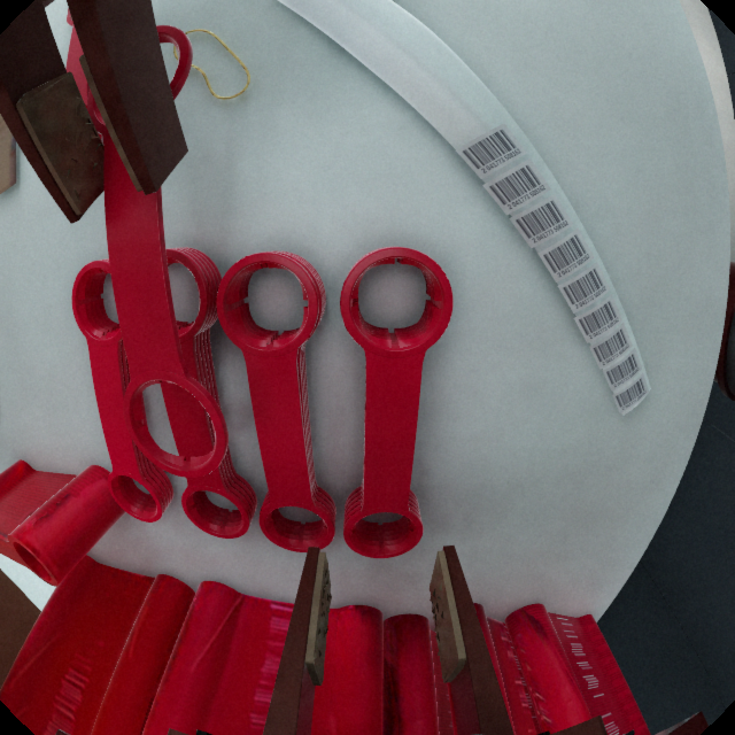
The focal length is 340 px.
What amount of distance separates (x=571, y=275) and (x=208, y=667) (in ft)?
1.01

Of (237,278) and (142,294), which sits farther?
(237,278)

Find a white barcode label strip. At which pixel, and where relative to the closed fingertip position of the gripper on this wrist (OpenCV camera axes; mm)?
(391,52), offset (5, -194, -5)

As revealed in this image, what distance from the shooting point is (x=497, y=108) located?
105 mm

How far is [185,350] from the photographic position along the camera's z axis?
0.410ft

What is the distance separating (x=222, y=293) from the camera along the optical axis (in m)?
0.12

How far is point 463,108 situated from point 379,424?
13.2cm

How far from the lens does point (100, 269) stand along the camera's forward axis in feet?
0.38

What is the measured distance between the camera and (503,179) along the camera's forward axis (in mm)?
114

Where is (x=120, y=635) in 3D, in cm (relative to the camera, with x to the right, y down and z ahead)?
(-19.1, 20.7, 15.5)

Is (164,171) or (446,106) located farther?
(446,106)

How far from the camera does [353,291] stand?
0.12 m

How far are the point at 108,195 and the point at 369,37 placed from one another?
0.379 feet

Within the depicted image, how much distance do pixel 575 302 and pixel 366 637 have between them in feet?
0.80

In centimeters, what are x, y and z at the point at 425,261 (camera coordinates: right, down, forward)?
(2.0, -3.6, 11.0)

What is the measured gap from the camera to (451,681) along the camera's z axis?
6.6 centimetres

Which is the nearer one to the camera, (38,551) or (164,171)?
(164,171)

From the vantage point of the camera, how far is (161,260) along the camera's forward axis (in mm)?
77

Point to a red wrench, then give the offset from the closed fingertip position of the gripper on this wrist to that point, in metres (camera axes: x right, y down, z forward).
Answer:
[383,380], offset (0.001, -0.063, 0.026)

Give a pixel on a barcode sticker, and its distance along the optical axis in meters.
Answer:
(508,193), 0.117 meters
